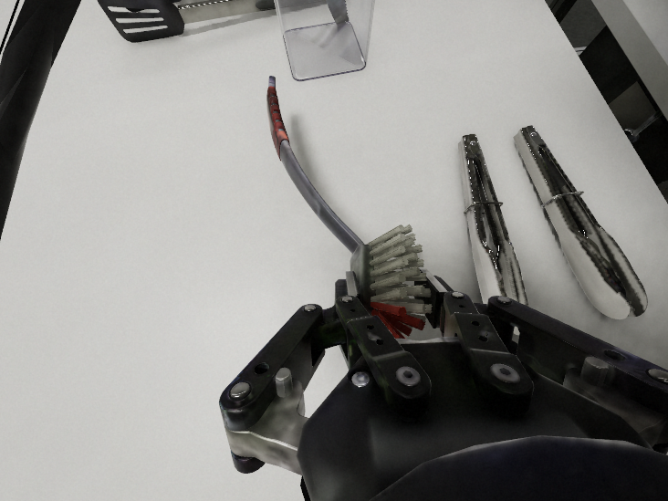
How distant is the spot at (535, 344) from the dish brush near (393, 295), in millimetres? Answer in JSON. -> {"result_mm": 57}
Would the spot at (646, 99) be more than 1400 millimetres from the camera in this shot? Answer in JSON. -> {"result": false}
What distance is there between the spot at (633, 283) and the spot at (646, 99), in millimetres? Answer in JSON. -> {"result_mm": 839}
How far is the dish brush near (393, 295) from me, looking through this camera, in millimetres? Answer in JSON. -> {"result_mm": 117}
